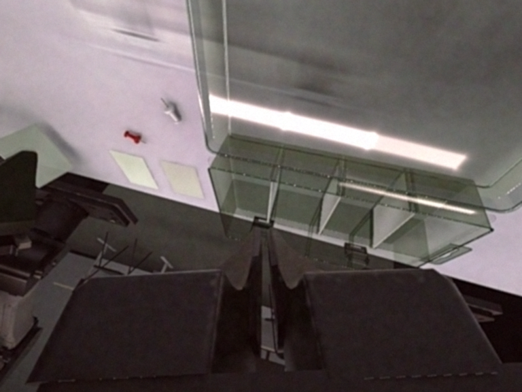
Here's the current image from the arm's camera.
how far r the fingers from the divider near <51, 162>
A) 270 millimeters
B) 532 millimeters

A) 270 millimeters

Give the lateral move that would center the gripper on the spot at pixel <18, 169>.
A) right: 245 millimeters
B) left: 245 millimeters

B) left: 245 millimeters

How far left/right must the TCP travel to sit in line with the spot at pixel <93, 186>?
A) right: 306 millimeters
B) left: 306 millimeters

B) left: 306 millimeters

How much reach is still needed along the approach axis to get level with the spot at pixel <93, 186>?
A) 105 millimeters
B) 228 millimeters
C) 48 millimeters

B) 228 millimeters

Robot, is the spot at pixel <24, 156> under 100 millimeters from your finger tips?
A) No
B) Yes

A) No

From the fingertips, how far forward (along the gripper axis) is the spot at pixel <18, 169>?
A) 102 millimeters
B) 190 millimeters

A) 102 millimeters

